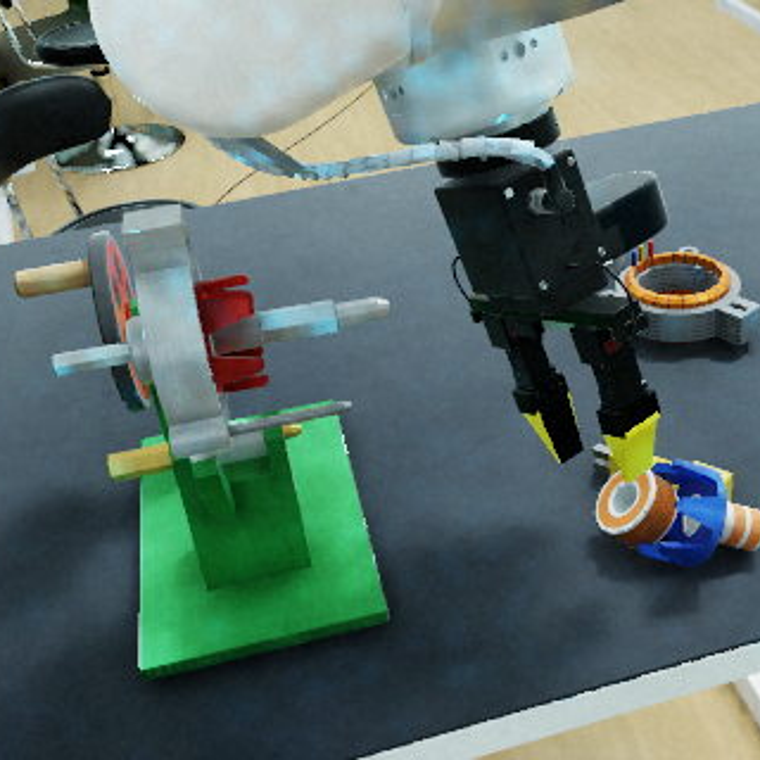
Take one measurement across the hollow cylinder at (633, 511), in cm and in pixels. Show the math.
Physical span ≈ 4.3 cm
Edge pixels: (616, 538), (657, 476)
Span in the image = √((657 - 616)² + (538 - 476)²) = 74 px
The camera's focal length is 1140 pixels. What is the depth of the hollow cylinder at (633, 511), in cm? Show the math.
Depth = focal length · physical span / span in the image = 1140 · 4.3 / 74 = 66.2 cm
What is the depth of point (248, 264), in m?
1.019
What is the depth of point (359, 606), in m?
0.628
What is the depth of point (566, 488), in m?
0.721
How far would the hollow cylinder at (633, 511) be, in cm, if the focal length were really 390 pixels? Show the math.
Depth = focal length · physical span / span in the image = 390 · 4.3 / 74 = 22.7 cm
